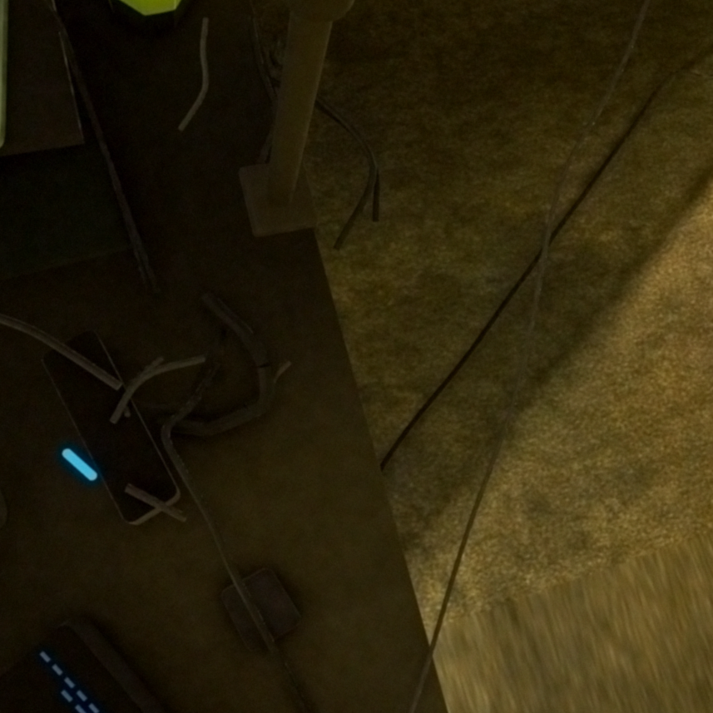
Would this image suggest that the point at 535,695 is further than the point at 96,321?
Yes

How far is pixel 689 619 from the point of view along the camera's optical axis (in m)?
1.426

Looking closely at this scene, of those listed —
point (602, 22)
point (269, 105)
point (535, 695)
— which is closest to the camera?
point (269, 105)

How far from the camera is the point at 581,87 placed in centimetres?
161.1

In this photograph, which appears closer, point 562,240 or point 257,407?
point 257,407

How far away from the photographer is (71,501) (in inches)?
23.01

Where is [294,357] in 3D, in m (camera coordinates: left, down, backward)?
(0.052, 0.001, -0.637)

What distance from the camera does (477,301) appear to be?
1478 mm

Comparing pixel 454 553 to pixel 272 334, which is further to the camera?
pixel 454 553

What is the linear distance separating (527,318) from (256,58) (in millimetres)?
960

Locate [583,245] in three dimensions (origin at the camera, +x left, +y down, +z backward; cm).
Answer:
(-45.4, -22.1, -154.0)

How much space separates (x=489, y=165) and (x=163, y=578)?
1.178m

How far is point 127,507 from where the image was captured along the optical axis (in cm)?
54.0

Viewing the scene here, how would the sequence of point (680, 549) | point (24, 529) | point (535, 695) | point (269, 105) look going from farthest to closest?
1. point (680, 549)
2. point (535, 695)
3. point (269, 105)
4. point (24, 529)

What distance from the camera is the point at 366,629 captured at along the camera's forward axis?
603mm

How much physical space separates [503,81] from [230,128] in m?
1.066

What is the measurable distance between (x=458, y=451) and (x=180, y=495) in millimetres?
880

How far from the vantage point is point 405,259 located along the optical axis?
4.820 feet

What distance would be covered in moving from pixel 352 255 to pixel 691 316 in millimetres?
699

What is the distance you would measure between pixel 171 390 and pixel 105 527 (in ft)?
0.384

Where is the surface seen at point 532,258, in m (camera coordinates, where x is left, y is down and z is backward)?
(-0.347, -0.193, -1.516)

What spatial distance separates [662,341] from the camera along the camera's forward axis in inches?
60.20

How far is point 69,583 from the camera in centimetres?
57.3
